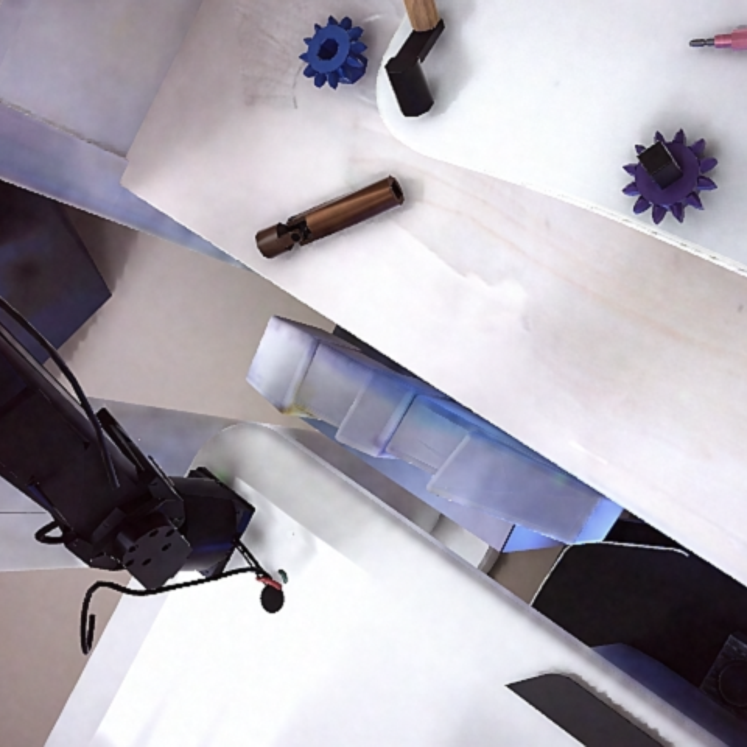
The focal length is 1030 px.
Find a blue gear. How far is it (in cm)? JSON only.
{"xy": [329, 55], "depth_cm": 71.1}
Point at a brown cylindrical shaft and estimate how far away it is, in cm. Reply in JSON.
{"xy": [349, 210], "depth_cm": 68.8}
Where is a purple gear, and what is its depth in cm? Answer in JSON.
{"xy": [680, 165], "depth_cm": 53.1}
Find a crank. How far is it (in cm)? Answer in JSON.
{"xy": [427, 25], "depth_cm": 61.6}
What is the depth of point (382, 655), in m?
0.633
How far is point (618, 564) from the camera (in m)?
1.211
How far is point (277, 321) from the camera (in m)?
1.015
